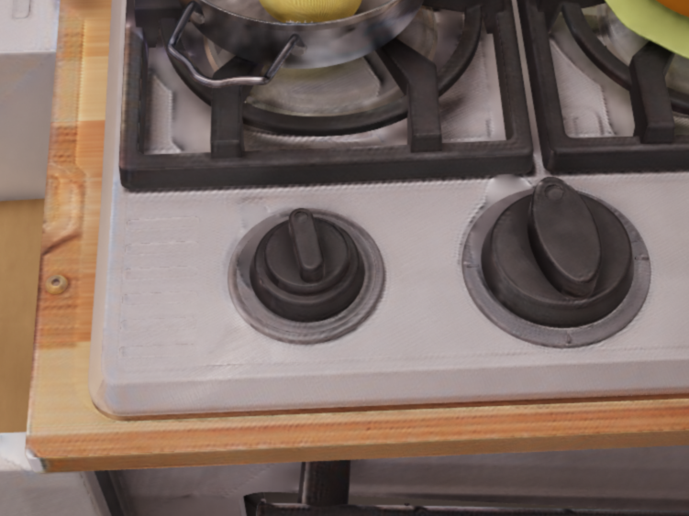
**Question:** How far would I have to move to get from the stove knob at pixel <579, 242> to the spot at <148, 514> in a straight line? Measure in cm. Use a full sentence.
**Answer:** The stove knob at pixel <579, 242> and the spot at <148, 514> are 22.7 cm apart.

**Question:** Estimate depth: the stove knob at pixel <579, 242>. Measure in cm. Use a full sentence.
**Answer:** The stove knob at pixel <579, 242> sits 39.9 cm from the camera.

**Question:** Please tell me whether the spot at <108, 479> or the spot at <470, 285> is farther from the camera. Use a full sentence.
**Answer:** Of the pair the spot at <108, 479> and the spot at <470, 285>, the one farther out is the spot at <108, 479>.

